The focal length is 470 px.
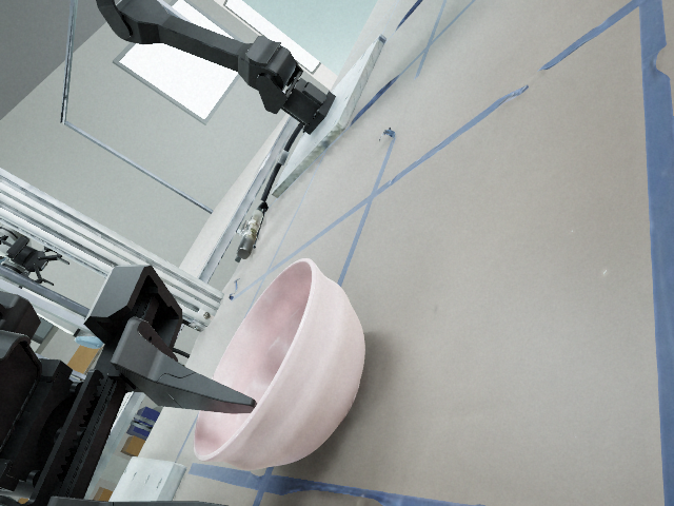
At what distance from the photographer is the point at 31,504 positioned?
205mm

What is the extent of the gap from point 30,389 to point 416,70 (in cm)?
47.8

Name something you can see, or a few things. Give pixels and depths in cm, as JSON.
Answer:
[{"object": "pink bowl", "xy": [311, 365], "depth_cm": 21.5}]

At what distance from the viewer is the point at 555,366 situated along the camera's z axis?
0.518 ft

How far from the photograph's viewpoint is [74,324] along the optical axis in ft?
4.13

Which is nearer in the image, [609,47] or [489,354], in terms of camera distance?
[489,354]

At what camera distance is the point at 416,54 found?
0.58 metres

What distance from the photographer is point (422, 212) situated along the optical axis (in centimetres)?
31.3

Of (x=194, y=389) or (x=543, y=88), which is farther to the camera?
(x=543, y=88)

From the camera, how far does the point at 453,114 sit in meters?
0.36

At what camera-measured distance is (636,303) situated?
145 millimetres

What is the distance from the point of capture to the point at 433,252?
271mm

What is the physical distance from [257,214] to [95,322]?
636 millimetres

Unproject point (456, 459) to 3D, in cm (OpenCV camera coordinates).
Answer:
(4.4, 7.6, 17.2)

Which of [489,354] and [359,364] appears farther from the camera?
[359,364]

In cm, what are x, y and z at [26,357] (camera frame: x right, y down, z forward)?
(-14.0, 4.7, 21.2)

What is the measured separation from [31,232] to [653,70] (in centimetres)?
75.4

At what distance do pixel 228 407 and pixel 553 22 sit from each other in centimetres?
30.7
